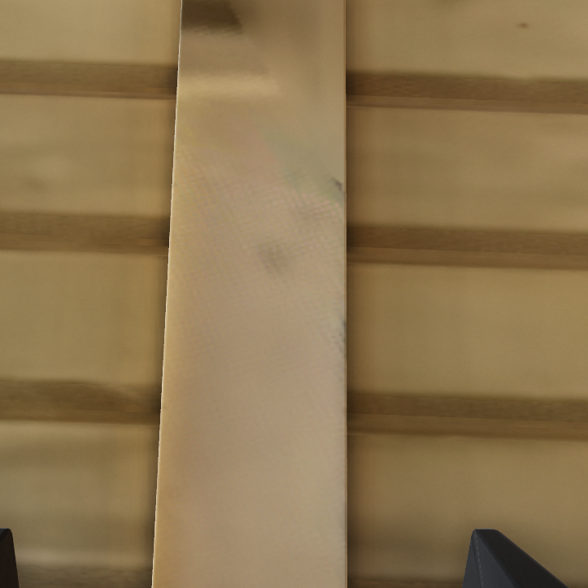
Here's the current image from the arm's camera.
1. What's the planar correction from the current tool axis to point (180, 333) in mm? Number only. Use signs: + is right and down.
(-11, -10)
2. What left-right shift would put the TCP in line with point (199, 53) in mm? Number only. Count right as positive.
-9
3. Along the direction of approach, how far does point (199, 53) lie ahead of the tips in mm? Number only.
78
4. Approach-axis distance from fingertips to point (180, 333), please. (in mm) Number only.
43
